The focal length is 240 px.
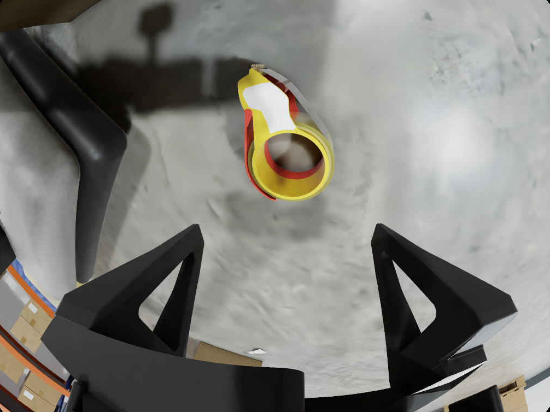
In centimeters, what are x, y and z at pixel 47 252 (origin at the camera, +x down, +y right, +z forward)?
(6.3, -30.6, 20.6)

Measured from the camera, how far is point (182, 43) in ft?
0.727

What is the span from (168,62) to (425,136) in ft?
1.083

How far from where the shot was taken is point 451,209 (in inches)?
10.87

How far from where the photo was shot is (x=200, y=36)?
0.215m

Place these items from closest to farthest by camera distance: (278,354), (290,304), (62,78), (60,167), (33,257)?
(60,167)
(62,78)
(33,257)
(290,304)
(278,354)

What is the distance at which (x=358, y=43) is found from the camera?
195 millimetres

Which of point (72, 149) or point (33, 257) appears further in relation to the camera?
point (33, 257)

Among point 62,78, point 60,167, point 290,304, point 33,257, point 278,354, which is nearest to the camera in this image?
point 60,167

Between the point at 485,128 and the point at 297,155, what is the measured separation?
0.256m

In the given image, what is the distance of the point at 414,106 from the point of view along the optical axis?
218 millimetres

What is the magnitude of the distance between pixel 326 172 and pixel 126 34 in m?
0.325

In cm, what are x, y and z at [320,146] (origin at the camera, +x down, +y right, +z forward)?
(-5.4, 4.2, 20.9)

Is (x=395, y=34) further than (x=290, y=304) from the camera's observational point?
No

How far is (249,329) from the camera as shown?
1.871 feet

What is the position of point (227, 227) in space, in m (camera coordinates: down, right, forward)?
(0.035, -0.077, 0.371)

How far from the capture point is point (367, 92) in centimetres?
22.3

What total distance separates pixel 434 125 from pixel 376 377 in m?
0.953

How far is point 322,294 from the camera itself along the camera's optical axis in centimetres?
42.5

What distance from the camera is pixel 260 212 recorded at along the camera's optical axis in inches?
13.45

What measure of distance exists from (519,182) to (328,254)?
0.346 meters

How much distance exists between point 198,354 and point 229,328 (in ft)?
0.756

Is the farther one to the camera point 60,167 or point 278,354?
point 278,354
